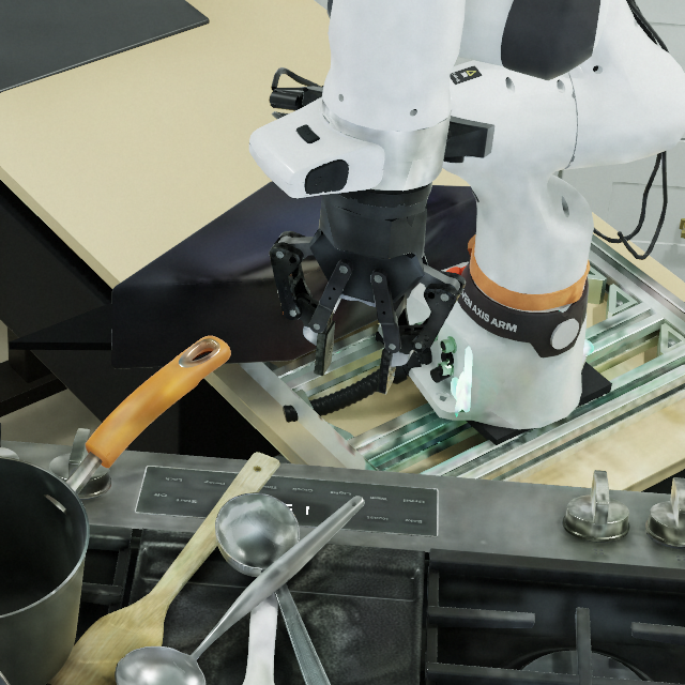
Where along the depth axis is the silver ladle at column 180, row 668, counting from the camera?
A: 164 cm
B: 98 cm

A

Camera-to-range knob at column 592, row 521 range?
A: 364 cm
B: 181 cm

B

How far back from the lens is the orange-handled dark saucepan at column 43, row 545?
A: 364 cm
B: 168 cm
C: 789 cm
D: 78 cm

B

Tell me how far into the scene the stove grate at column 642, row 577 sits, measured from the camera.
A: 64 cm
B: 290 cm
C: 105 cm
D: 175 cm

D

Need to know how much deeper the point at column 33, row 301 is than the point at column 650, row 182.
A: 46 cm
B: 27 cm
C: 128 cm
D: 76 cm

A

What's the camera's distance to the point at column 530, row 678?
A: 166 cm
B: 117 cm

A

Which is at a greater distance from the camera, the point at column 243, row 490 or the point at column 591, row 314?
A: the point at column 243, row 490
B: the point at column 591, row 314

B

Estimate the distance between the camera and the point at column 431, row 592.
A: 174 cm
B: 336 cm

A

